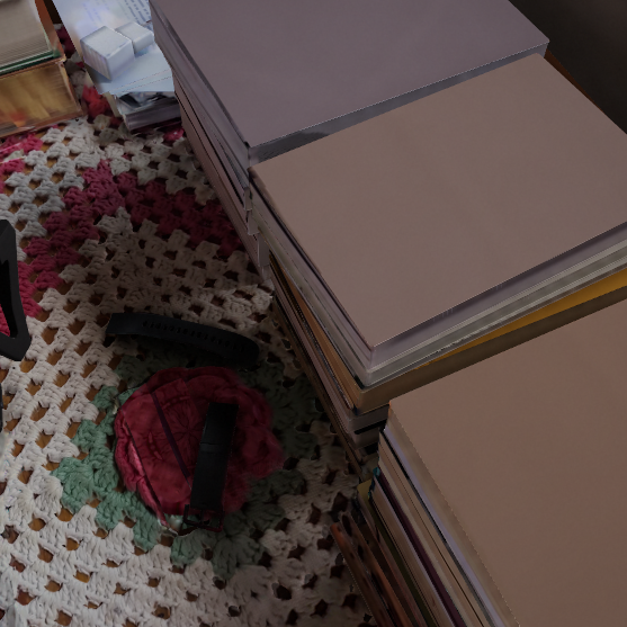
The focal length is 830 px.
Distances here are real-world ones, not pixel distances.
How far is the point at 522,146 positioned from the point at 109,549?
36.0cm

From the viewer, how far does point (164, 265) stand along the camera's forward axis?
657 millimetres

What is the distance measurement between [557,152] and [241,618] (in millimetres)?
340

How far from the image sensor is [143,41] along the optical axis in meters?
0.71

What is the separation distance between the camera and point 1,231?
438 millimetres

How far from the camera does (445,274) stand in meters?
0.44

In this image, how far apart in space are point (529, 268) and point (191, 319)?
281mm

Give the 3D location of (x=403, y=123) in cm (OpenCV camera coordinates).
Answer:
(5.5, -11.6, 50.3)

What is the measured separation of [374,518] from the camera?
524 mm

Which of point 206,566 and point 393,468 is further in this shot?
point 206,566

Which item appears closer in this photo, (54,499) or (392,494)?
(392,494)

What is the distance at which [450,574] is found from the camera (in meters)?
0.40

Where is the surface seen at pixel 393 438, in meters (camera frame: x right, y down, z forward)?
(0.040, 0.062, 0.411)

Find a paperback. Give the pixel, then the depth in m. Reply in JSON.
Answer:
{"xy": [394, 278], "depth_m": 0.438}

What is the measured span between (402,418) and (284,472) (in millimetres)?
190

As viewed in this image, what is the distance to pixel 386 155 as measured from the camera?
487 mm

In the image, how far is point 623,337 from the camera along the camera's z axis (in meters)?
0.42

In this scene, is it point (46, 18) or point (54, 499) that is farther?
point (46, 18)
